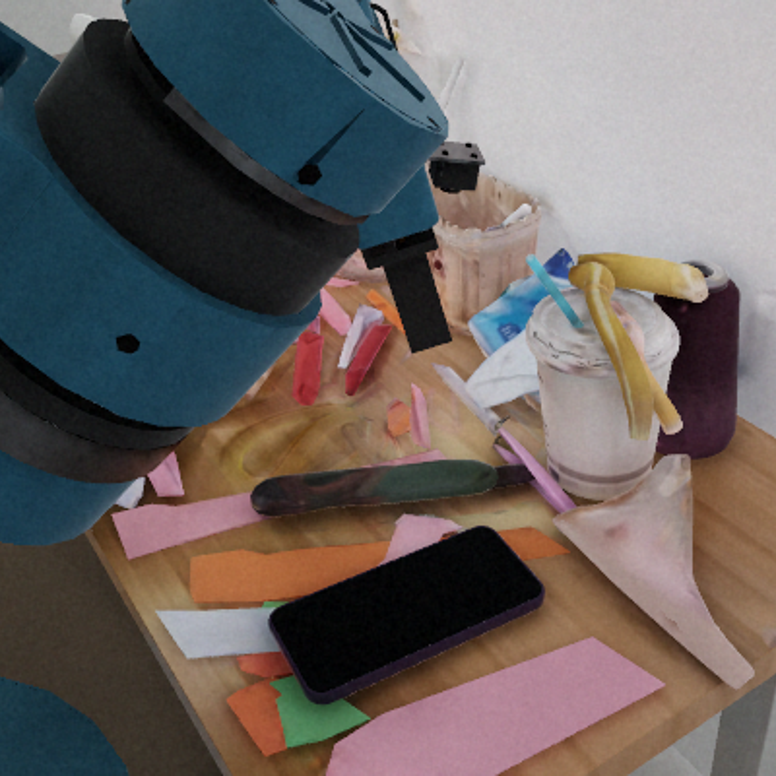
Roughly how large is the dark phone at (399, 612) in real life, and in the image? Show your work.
Physical size: about 14.8 cm
Endpoints: (287, 662), (521, 558)
Apparent size = sqrt((521 - 287)^2 + (662 - 558)^2) = 256 px
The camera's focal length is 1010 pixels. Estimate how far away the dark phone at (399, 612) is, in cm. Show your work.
Depth = focal length * physical size / apparent size = 1010 * 14.8 / 256 = 58.4 cm
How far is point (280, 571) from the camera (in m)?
0.608
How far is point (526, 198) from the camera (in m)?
0.816
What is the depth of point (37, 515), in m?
0.251
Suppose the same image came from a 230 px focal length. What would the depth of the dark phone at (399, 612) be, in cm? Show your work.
Depth = focal length * physical size / apparent size = 230 * 14.8 / 256 = 13.3 cm
